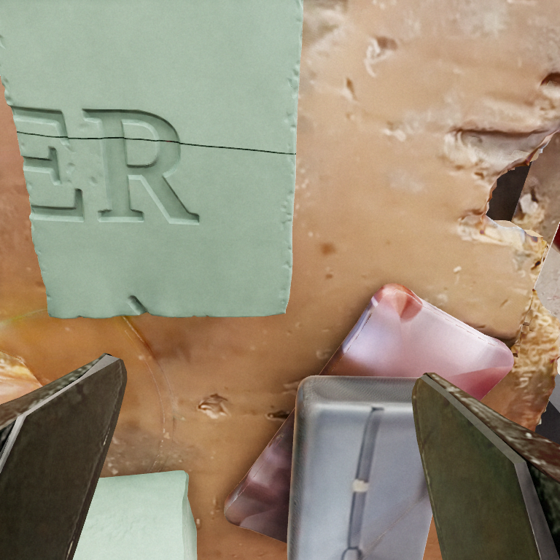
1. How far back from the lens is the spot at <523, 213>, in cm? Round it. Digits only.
25
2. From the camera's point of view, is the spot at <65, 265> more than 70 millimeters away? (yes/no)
Yes.
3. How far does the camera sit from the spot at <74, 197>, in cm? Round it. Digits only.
14
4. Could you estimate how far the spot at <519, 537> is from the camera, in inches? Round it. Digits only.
3
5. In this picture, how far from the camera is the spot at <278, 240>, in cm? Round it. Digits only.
15
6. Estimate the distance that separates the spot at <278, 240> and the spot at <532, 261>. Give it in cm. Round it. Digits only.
15
